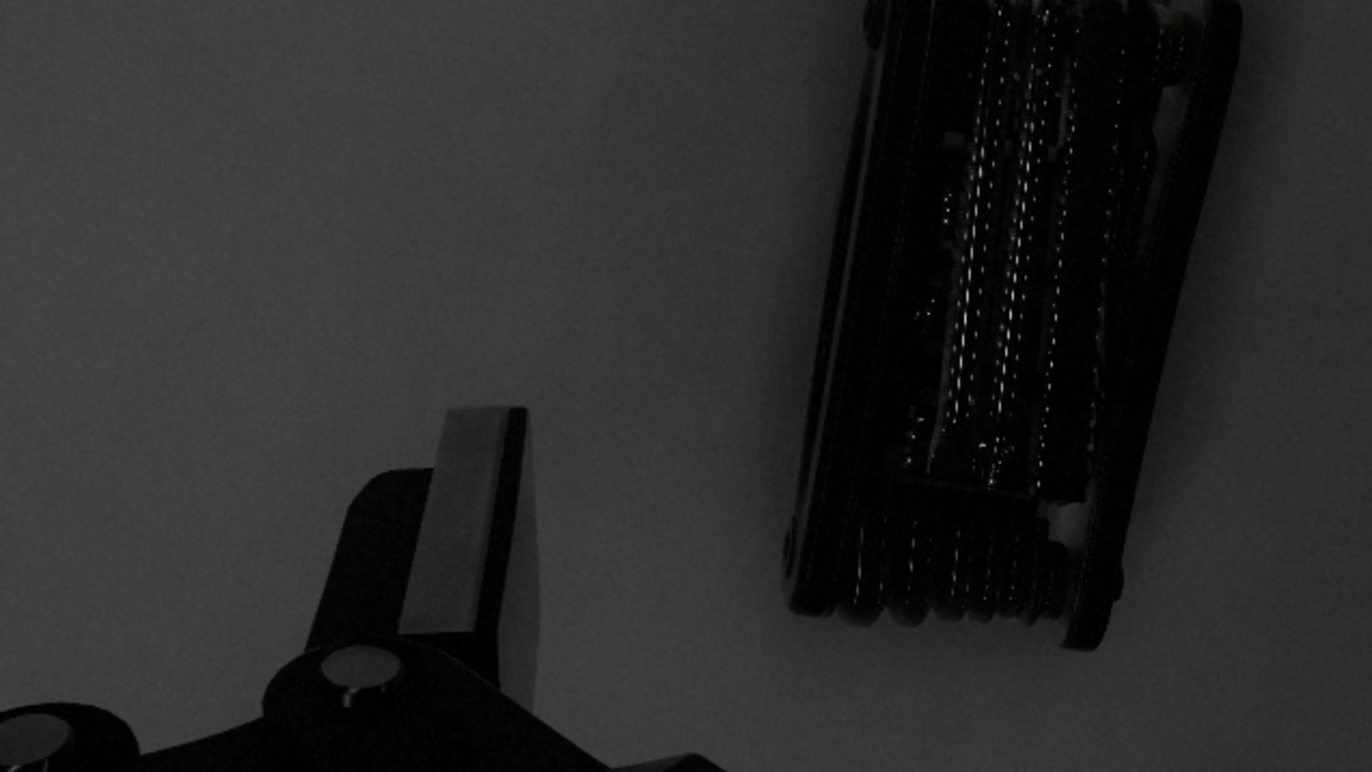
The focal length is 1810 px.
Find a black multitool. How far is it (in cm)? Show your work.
Position in the image: (1027, 359)
Edges: (821, 274), (1170, 329)
Apparent size = √((1170 - 821)² + (329 - 274)²) = 353 px
Actual size ≈ 4.5 cm
Distance from the camera = focal length × actual size / apparent size = 1810 × 4.5 / 353 = 23.1 cm
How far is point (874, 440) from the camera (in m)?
0.241
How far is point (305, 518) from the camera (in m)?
0.262
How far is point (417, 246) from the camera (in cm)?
24.9
